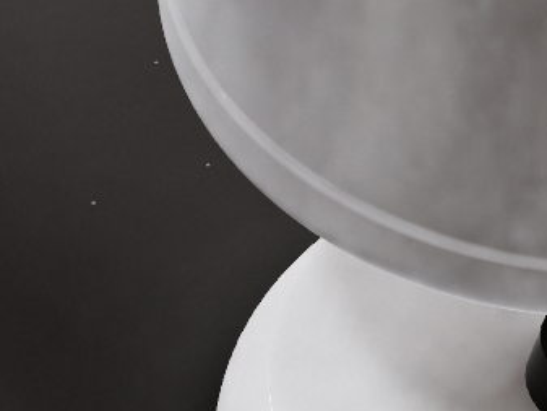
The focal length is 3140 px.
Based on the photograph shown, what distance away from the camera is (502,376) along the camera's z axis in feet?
1.796

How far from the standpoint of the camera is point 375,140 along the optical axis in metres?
0.475

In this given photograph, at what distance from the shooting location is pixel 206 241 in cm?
60.4

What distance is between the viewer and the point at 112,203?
611 mm

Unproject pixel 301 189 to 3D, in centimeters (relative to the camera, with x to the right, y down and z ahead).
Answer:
(0.4, -0.3, 49.2)

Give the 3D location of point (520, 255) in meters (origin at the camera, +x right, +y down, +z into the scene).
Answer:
(0.038, 0.008, 0.483)

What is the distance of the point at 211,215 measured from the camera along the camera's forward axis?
61.0cm

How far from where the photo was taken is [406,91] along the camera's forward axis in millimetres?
465

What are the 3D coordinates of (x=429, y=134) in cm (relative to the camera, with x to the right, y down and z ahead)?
(2.3, -1.1, 46.9)

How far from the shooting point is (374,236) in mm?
488

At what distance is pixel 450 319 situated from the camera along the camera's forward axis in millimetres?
557

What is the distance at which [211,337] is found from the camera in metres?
0.586
